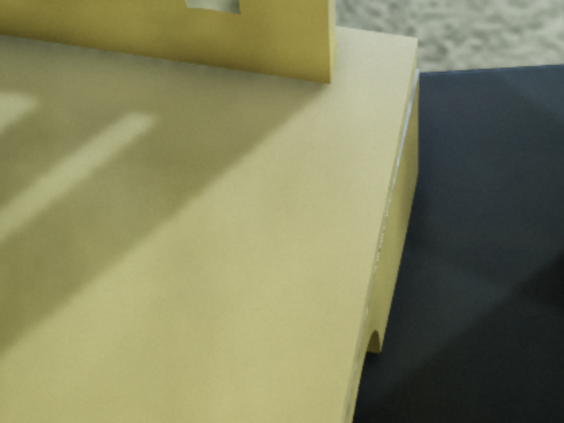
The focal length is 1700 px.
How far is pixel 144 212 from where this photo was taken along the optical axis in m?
0.551

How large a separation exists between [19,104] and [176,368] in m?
0.114

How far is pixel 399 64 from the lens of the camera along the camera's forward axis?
578mm

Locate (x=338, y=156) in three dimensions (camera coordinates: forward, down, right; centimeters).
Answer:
(56.0, -1.8, 1.9)

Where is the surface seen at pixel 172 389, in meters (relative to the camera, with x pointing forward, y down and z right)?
(0.518, 0.054, -0.033)

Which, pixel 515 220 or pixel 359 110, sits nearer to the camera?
pixel 359 110

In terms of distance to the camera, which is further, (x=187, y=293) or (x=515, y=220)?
(x=515, y=220)

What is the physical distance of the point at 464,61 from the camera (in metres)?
1.162

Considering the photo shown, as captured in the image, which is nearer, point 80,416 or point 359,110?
point 80,416

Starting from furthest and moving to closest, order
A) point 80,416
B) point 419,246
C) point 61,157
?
1. point 419,246
2. point 61,157
3. point 80,416

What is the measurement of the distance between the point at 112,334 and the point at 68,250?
0.034m

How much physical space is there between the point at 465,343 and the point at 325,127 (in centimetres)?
10.5

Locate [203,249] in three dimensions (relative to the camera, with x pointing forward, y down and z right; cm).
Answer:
(54.3, 1.2, -2.5)

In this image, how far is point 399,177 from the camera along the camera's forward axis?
23.15 inches

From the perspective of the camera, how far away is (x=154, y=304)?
0.534m

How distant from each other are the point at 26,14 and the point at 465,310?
0.190 m

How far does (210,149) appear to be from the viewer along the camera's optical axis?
0.563 meters

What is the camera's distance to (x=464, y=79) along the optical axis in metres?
0.678

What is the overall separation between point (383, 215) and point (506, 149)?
12.5 cm

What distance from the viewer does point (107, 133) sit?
568 mm

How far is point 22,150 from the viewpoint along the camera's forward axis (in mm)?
566

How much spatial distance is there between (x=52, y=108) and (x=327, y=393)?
140 mm

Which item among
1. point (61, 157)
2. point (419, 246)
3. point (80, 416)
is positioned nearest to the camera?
point (80, 416)
